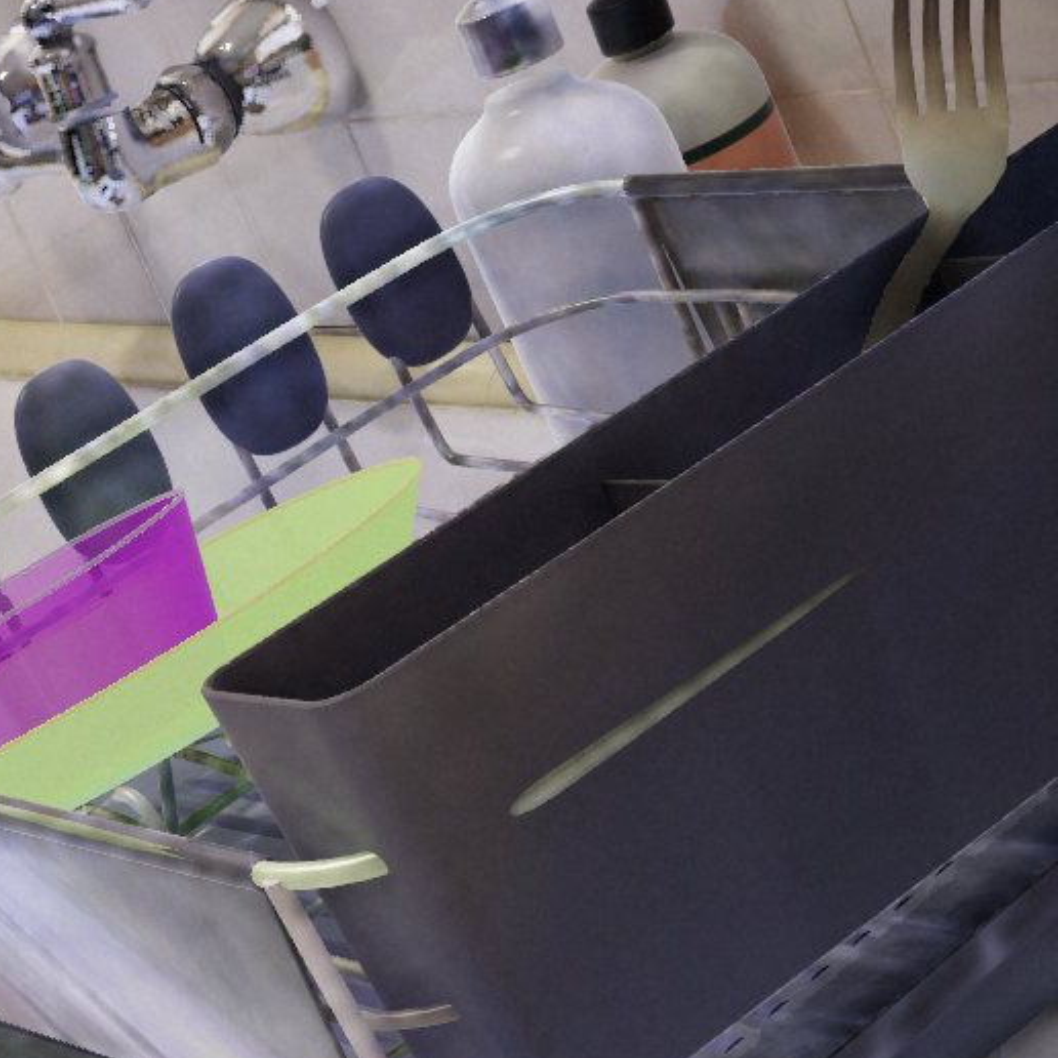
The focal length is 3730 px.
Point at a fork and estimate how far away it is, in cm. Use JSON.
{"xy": [977, 144], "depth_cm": 82.1}
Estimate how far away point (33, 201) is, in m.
1.721
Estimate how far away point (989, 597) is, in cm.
75.5
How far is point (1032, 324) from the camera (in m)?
0.761
